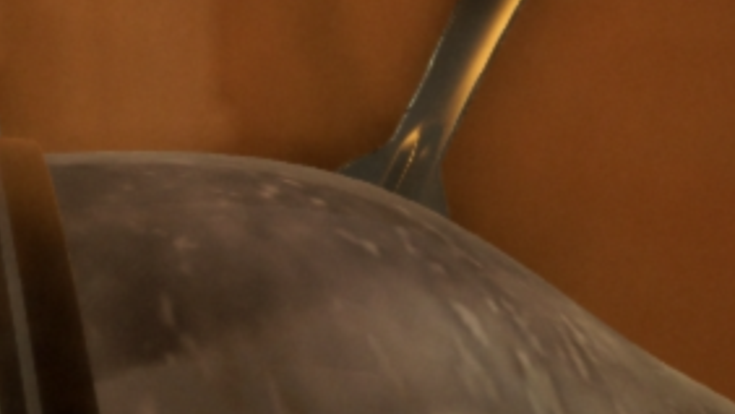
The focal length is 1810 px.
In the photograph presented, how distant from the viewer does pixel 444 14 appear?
0.245m

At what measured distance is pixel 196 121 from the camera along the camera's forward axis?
248mm

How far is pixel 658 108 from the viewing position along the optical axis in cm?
24.4

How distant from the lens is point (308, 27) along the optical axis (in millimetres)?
246

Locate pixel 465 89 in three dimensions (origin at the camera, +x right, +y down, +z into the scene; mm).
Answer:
(13, -16, 240)

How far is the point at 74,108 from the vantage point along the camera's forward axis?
248 millimetres

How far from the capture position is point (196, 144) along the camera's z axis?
248 millimetres

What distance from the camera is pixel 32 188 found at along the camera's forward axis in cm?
13.3

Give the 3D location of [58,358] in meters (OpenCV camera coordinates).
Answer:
(-0.020, 0.010, 0.119)

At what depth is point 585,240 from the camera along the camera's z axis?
247 mm

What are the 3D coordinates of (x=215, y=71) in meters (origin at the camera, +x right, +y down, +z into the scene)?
(-0.021, -0.018, 0.247)

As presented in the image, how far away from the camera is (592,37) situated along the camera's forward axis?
0.800ft
